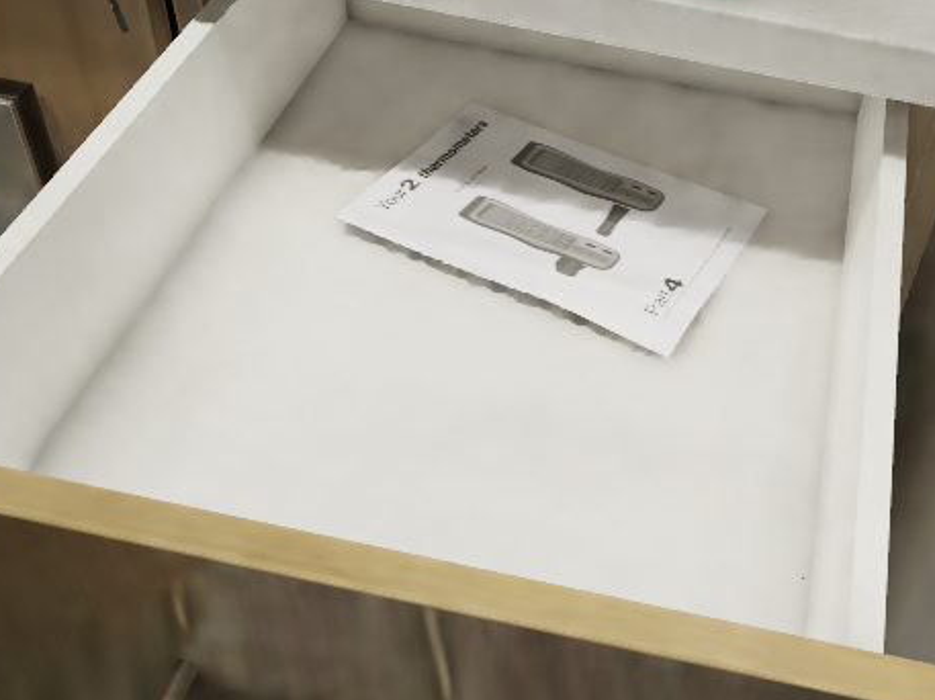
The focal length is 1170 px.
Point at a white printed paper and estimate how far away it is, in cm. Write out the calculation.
Pixel: (455, 211)
Endpoints: (411, 154), (718, 284)
Apparent size = √((718 − 411)² + (284 − 154)²) = 333 px
Physical size ≈ 20.9 cm
Distance from the camera = focal length × physical size / apparent size = 1170 × 20.9 / 333 = 73.4 cm
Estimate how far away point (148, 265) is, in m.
0.617
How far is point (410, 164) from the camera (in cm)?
71.4
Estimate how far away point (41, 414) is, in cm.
54.6
